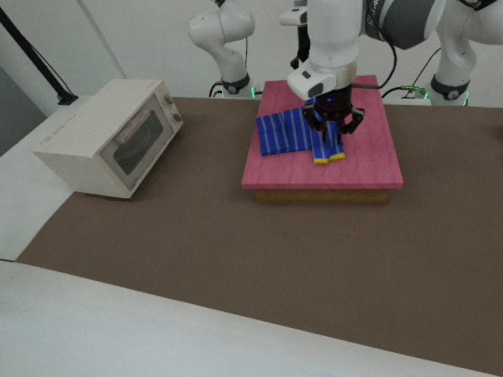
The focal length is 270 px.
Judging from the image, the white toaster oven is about 41.6 cm long.
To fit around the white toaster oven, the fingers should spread 27.3 cm.
